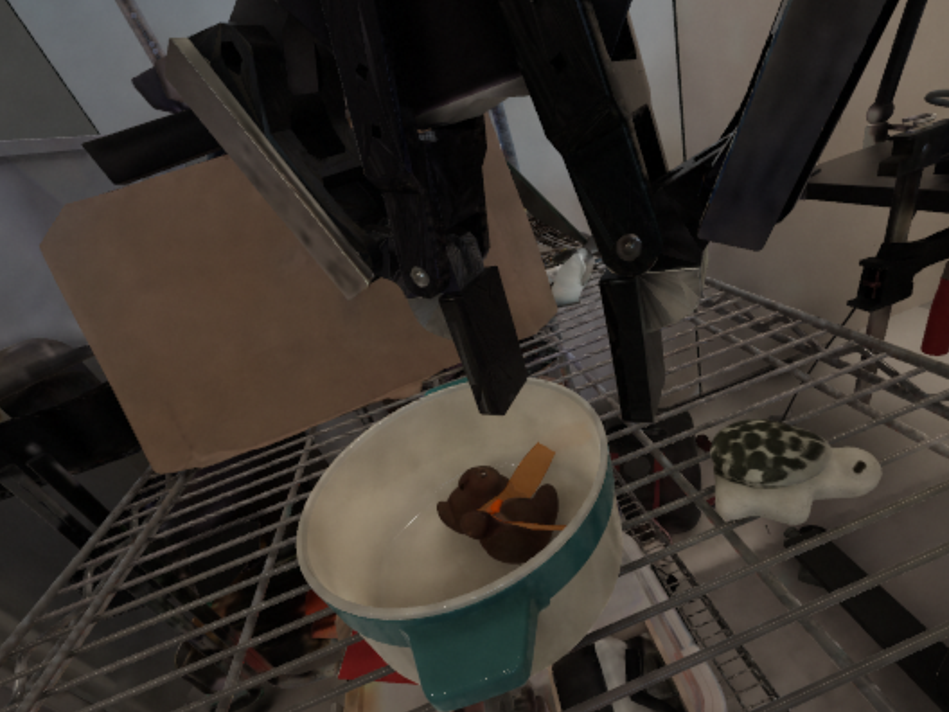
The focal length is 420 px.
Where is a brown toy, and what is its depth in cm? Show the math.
Position in the image: (502, 527)
Edges: (454, 531), (556, 493)
Span in pixels = √((556 − 454)² + (531 − 493)²) = 109 px
Actual span ≈ 5.0 cm
Distance from the camera = focal length × actual span ÷ span in pixels = 420 × 5.0 ÷ 109 = 19.3 cm
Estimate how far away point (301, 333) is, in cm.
36.9
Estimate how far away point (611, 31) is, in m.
0.069
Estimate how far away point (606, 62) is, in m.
0.062
